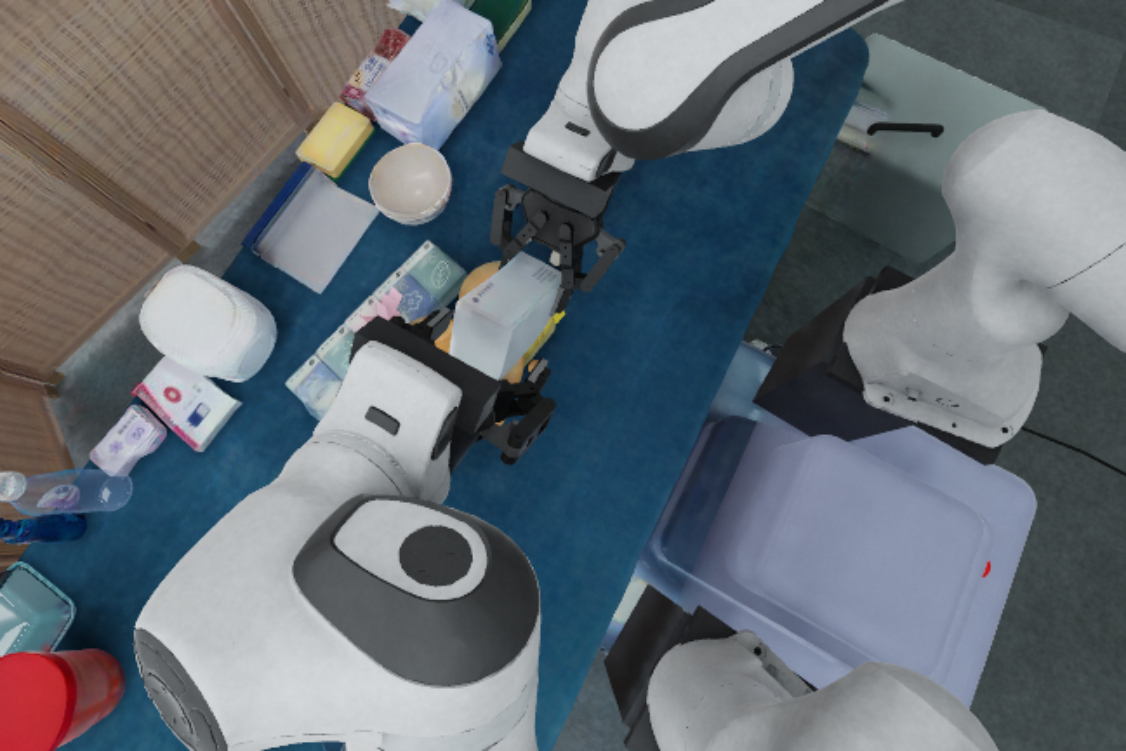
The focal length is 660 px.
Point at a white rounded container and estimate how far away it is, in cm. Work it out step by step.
Position in the image: (188, 329)
Endpoints: (146, 292), (267, 358)
Apparent size = √((267 − 146)² + (358 − 292)²) = 138 px
True size ≈ 17.5 cm
Distance from the camera = focal length × true size ÷ apparent size = 660 × 17.5 ÷ 138 = 83.7 cm
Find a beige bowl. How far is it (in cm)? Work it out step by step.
Position in the image: (398, 193)
Endpoints: (373, 200), (448, 163)
Apparent size = √((448 − 373)² + (200 − 163)²) = 84 px
True size ≈ 11.8 cm
Distance from the camera = focal length × true size ÷ apparent size = 660 × 11.8 ÷ 84 = 92.7 cm
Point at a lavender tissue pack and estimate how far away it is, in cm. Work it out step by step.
Position in the image: (470, 58)
Endpoints: (391, 135), (484, 18)
Apparent size = √((484 − 391)² + (135 − 18)²) = 149 px
True size ≈ 22.3 cm
Distance from the camera = focal length × true size ÷ apparent size = 660 × 22.3 ÷ 149 = 98.8 cm
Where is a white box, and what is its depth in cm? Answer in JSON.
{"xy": [503, 332], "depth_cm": 57.3}
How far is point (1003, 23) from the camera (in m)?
1.84
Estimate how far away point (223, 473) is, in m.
0.88
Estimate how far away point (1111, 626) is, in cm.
135.4
